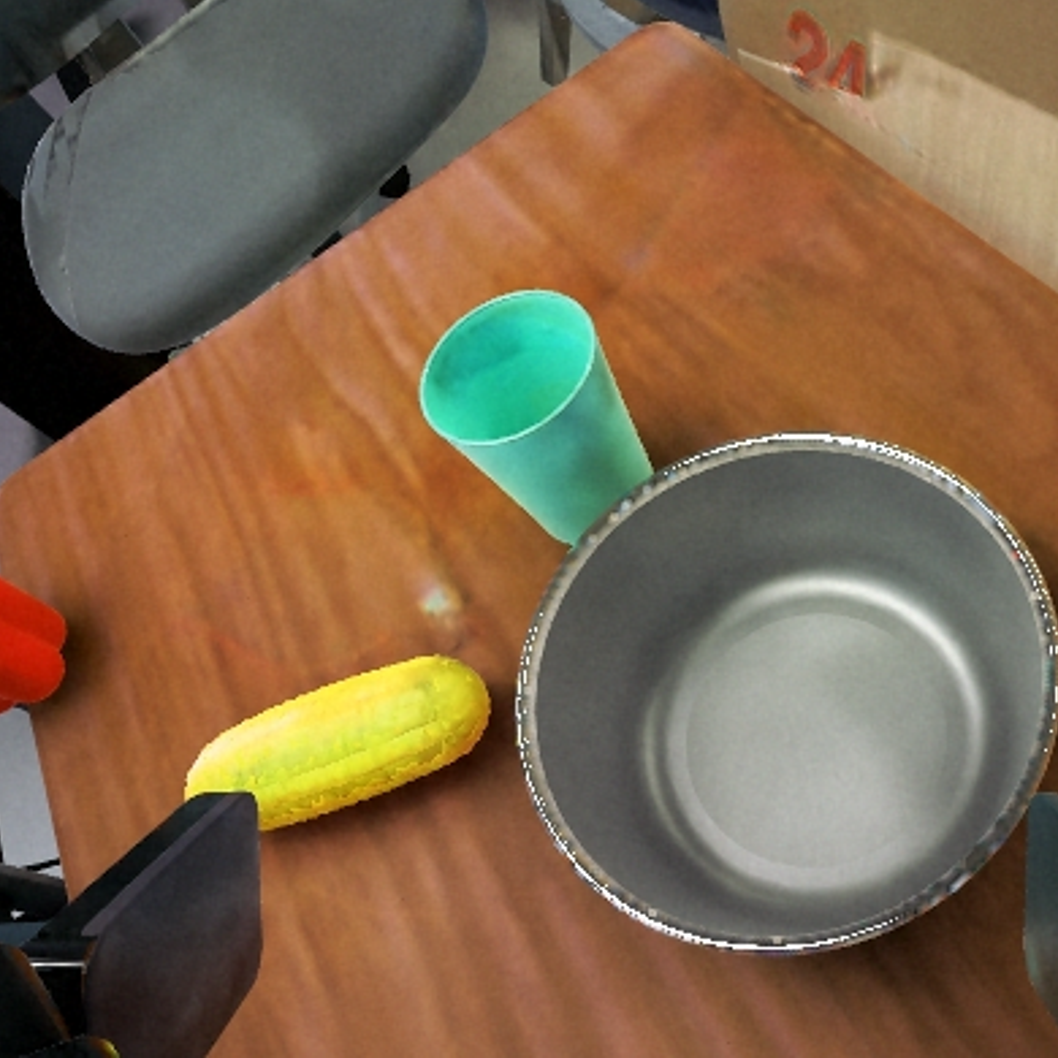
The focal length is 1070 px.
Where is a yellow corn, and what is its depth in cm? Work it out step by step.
Position in the image: (373, 717)
Edges: (317, 692), (356, 802)
Span in the image = √((356 - 317)² + (802 - 692)²) = 117 px
Real span ≈ 3.2 cm
Distance from the camera = focal length × real span / span in the image = 1070 × 3.2 / 117 = 29.3 cm
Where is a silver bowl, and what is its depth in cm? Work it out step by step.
Position in the image: (741, 793)
Edges: (789, 432), (789, 954)
Span in the image = 954 - 432 = 522 px
Real span ≈ 11.9 cm
Distance from the camera = focal length × real span / span in the image = 1070 × 11.9 / 522 = 24.4 cm
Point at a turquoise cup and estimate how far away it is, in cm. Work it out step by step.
Position in the image: (541, 443)
Edges: (483, 470), (601, 351)
Span in the image = √((601 - 483)² + (470 - 351)²) = 168 px
Real span ≈ 4.4 cm
Distance from the camera = focal length × real span / span in the image = 1070 × 4.4 / 168 = 28.0 cm
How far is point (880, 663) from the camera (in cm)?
27.3
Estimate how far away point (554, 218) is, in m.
0.405
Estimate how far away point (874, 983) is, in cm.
23.9
